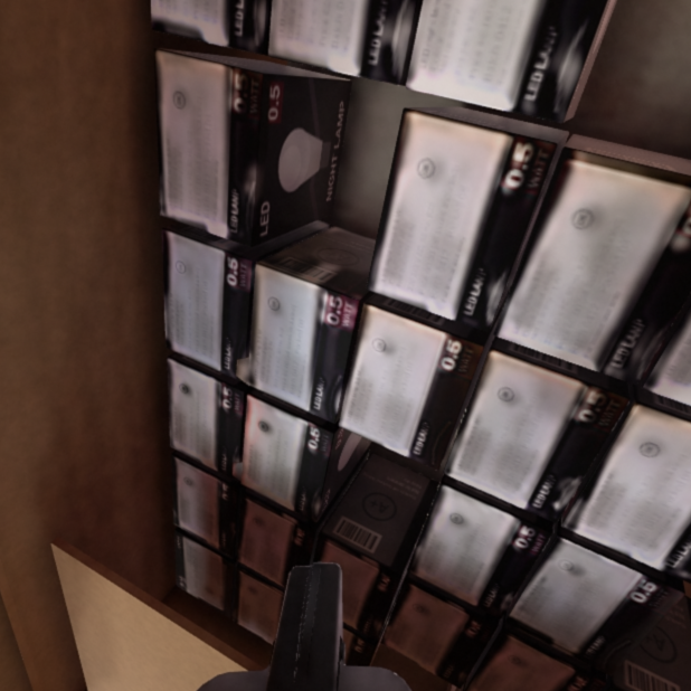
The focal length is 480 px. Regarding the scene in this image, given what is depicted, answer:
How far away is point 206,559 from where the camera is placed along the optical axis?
25.1 cm

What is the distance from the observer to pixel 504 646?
0.597 feet

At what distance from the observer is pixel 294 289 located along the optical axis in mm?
156

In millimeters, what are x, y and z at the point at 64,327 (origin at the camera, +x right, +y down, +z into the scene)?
(-90, -6, 158)

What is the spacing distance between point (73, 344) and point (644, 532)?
0.616 feet

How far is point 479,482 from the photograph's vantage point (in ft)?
0.512

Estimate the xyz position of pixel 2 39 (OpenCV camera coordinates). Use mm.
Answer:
(-80, -71, 116)

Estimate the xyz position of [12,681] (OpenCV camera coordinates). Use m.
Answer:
(-0.138, 0.140, 0.202)

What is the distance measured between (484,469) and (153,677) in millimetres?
145

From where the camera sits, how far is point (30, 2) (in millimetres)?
118

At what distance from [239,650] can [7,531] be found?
0.158 meters

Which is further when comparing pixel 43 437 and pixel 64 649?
pixel 64 649

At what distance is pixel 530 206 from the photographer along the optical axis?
0.382 ft

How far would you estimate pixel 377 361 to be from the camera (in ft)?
0.505

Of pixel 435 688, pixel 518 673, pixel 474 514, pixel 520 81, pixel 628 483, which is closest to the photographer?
pixel 520 81

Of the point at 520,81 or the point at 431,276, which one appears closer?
the point at 520,81

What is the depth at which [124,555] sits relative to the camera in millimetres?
231

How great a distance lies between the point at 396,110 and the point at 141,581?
256mm

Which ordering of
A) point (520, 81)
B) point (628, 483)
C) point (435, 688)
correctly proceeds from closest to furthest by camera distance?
point (520, 81) < point (628, 483) < point (435, 688)

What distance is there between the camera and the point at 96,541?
0.209m

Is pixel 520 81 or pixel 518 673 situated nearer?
pixel 520 81

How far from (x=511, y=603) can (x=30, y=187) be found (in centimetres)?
20.7

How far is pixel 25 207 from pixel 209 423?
103 millimetres
